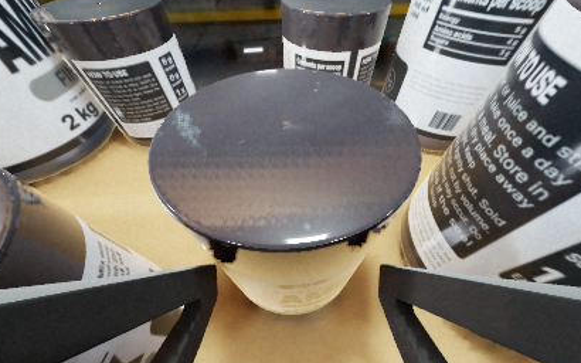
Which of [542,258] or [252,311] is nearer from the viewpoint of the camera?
[542,258]

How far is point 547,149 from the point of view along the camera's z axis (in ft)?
0.212

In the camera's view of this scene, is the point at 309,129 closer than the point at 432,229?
Yes

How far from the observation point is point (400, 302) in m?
0.067

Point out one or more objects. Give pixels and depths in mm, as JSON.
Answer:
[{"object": "small black tub", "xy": [156, 91], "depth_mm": 204}]

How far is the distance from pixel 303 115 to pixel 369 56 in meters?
0.151

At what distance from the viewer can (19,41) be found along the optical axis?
17.3cm

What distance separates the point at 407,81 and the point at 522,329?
21.9 cm

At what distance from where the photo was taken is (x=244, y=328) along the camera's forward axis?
0.432 ft

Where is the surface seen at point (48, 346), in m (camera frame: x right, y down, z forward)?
(-0.033, 0.023, 0.029)

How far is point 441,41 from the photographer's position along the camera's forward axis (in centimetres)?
16.7

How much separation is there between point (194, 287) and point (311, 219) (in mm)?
44

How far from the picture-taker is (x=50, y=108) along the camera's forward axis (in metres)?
0.194

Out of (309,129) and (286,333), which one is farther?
(286,333)

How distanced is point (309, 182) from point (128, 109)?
222 mm

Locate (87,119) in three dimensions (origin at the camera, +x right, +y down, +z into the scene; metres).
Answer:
(-0.200, -0.059, 0.222)

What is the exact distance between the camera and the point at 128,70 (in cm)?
18.4

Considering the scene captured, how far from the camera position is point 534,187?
6.9cm
